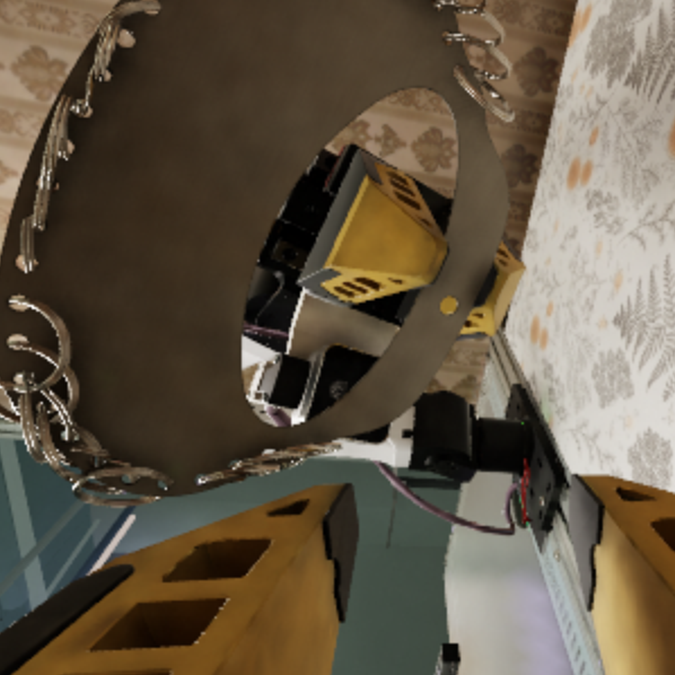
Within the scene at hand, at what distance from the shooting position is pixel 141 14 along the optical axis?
0.121m

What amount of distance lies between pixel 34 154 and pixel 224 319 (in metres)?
0.054

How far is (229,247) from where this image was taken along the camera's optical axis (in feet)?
0.459

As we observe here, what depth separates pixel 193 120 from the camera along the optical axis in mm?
129

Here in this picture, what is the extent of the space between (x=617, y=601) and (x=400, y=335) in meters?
0.104

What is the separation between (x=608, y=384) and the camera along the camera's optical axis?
0.353 meters

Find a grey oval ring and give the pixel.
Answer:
[154,290]

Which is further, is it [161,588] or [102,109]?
[102,109]

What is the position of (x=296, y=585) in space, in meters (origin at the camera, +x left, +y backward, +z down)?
(0.003, -0.070, 0.033)

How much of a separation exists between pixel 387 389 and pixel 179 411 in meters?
0.060

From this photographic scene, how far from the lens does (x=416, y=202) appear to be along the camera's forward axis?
166 millimetres

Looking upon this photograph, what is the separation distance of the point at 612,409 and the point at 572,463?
0.095 meters

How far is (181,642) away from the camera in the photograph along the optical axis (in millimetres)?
67

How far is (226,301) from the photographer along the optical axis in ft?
0.474

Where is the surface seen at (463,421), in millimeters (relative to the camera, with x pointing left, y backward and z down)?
(-150, -505, 91)

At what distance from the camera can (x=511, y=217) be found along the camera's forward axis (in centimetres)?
72.0

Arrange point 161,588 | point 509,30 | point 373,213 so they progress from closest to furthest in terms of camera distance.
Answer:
point 161,588
point 373,213
point 509,30

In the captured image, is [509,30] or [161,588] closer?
[161,588]
